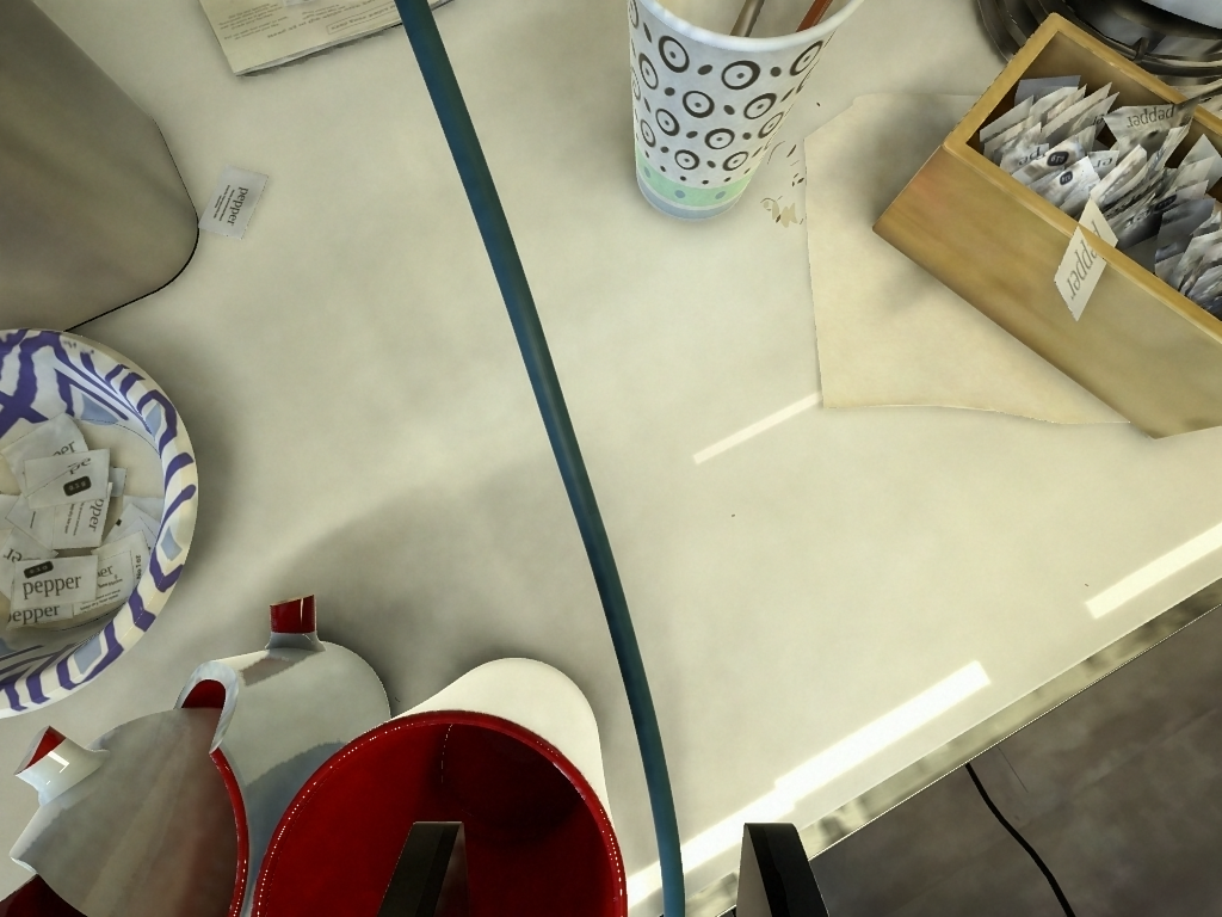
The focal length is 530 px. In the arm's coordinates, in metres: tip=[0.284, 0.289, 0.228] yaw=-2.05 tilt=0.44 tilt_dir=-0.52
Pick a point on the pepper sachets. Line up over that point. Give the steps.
Pepper sachets: pixel (124, 560)
Where the gripper would land: (601, 660)
Gap right in the picture ≈ -0.216 m
Gap up in the picture ≈ 0.043 m
Picture right, in the arm's axes = (cos(yaw), sin(yaw)) = (cos(-2.05), sin(-2.05)) = (-0.461, -0.887)
Picture up, in the arm's axes = (-sin(yaw), cos(yaw)) = (0.887, -0.461)
Move = gap right · picture right + gap up · picture up = -0.216 · (-0.461, -0.887) + 0.043 · (0.887, -0.461) = (0.138, 0.172) m
Goal = tip + move = (0.284, 0.289) + (0.138, 0.172) = (0.422, 0.461) m
Length of the move = √(0.138² + 0.172²) = 0.221 m
Lined up before the move (within 0.02 m)? 0.221 ≥ 0.02, so no
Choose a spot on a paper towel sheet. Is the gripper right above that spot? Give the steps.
Paper towel sheet: pixel (859, 165)
Where the gripper would land: (601, 660)
Gap right in the picture ≈ 0.139 m
Gap up in the picture ≈ 0.256 m
Picture right, in the arm's axes = (cos(yaw), sin(yaw)) = (cos(-2.05), sin(-2.05)) = (-0.461, -0.887)
Picture up, in the arm's axes = (-sin(yaw), cos(yaw)) = (0.887, -0.461)
Move = gap right · picture right + gap up · picture up = 0.139 · (-0.461, -0.887) + 0.256 · (0.887, -0.461) = (0.163, -0.241) m
Goal = tip + move = (0.284, 0.289) + (0.163, -0.241) = (0.447, 0.048) m
Length of the move = √(0.163² + (-0.241)²) = 0.291 m
Lined up (within 0.02 m)? 0.291 ≥ 0.02, so no
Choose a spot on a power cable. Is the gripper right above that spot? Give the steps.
Power cable: pixel (442, 84)
Where the gripper would land: (601, 660)
Gap right in the picture ≈ -0.045 m
Gap up in the picture ≈ 0.173 m
Picture right, in the arm's axes = (cos(yaw), sin(yaw)) = (cos(-2.05), sin(-2.05)) = (-0.461, -0.887)
Picture up, in the arm's axes = (-sin(yaw), cos(yaw)) = (0.887, -0.461)
Move = gap right · picture right + gap up · picture up = -0.045 · (-0.461, -0.887) + 0.173 · (0.887, -0.461) = (0.174, -0.040) m
Goal = tip + move = (0.284, 0.289) + (0.174, -0.040) = (0.458, 0.249) m
Length of the move = √(0.174² + (-0.040)²) = 0.179 m
Lined up (within 0.02 m)? 0.179 ≥ 0.02, so no
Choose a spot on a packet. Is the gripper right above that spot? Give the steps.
Packet: pixel (50, 582)
Where the gripper would land: (601, 660)
Gap right in the picture ≈ -0.245 m
Gap up in the picture ≈ 0.034 m
Picture right, in the arm's axes = (cos(yaw), sin(yaw)) = (cos(-2.05), sin(-2.05)) = (-0.461, -0.887)
Picture up, in the arm's axes = (-sin(yaw), cos(yaw)) = (0.887, -0.461)
Move = gap right · picture right + gap up · picture up = -0.245 · (-0.461, -0.887) + 0.034 · (0.887, -0.461) = (0.143, 0.202) m
Goal = tip + move = (0.284, 0.289) + (0.143, 0.202) = (0.427, 0.491) m
Length of the move = √(0.143² + 0.202²) = 0.247 m
Lined up (within 0.02 m)? 0.247 ≥ 0.02, so no
